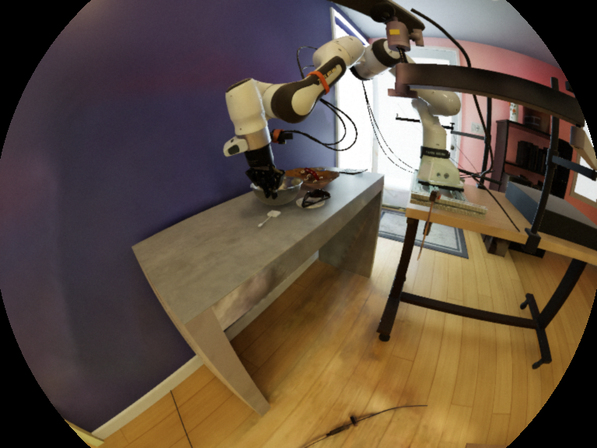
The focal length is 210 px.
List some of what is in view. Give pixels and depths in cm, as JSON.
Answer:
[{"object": "black sunglasses", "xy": [322, 194], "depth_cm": 78.5}]

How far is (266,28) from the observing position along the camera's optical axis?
70.9 centimetres

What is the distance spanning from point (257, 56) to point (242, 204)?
70.2 cm

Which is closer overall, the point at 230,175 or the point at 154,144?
the point at 154,144

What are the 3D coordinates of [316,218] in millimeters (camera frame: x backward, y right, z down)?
(-653, 57, -18)

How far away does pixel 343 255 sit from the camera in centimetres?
151.3

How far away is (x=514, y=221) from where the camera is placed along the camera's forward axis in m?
0.488

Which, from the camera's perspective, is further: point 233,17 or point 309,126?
point 309,126

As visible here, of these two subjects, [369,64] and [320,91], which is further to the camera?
[369,64]

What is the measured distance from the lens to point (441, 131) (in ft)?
2.113

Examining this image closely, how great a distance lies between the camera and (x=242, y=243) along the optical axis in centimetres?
53.8

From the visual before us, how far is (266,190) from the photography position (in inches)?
25.19

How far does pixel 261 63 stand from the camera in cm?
77.7

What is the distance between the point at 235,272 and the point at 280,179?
0.276 m

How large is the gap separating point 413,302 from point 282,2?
1891 millimetres

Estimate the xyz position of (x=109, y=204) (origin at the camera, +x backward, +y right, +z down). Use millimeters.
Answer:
(-451, -570, -60)

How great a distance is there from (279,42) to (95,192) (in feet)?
3.502

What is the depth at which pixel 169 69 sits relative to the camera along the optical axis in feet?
1.551
